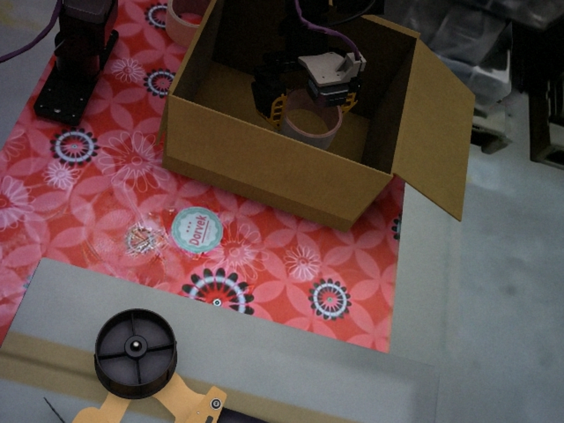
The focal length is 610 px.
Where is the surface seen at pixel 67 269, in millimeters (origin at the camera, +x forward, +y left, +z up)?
(630, 220, -59)

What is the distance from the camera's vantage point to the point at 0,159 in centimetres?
87.3

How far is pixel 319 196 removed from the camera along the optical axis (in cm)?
86.1

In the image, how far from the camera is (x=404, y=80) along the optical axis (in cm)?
90.1

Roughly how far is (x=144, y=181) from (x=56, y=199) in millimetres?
127

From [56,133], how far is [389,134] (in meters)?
0.491

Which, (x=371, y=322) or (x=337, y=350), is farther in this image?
(x=371, y=322)

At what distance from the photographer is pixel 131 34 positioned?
1.040 metres

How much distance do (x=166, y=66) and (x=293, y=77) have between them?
8.39 inches

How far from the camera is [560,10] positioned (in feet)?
5.395

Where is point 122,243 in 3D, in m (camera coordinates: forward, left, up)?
(0.858, 0.222, -0.045)

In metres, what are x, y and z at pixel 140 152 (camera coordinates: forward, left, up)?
(0.935, 0.216, 0.091)

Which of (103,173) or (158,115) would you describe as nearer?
(103,173)

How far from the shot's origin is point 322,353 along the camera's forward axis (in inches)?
25.72

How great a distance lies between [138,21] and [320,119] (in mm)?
356

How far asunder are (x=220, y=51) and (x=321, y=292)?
1.436ft

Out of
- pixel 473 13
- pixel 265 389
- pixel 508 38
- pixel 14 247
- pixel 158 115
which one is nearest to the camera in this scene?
pixel 265 389

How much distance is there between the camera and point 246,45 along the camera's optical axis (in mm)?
1005

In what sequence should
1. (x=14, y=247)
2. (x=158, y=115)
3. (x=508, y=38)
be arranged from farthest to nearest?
(x=508, y=38) → (x=158, y=115) → (x=14, y=247)

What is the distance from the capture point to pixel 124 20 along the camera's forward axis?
105.1cm

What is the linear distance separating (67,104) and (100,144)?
77mm

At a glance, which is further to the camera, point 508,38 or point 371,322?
point 508,38

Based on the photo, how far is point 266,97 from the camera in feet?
2.579
